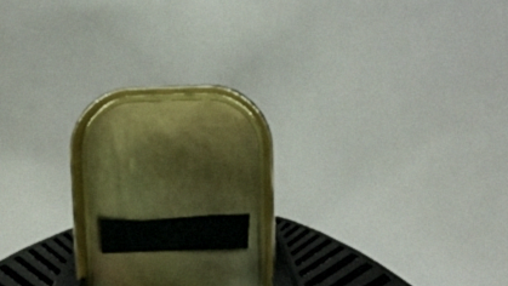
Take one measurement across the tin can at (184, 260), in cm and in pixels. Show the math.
Physical size ≈ 5.6 cm
Edge pixels: (75, 263), (275, 258)
Apparent size = √((275 − 75)² + (263 − 258)²) = 200 px
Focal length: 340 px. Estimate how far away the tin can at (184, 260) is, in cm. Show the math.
Distance = focal length × physical size ÷ apparent size = 340 × 5.6 ÷ 200 = 9.5 cm
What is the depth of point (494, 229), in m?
0.189
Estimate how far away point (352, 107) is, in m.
0.184
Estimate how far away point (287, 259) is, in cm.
9.8
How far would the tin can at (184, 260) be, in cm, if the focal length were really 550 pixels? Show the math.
Distance = focal length × physical size ÷ apparent size = 550 × 5.6 ÷ 200 = 15.4 cm
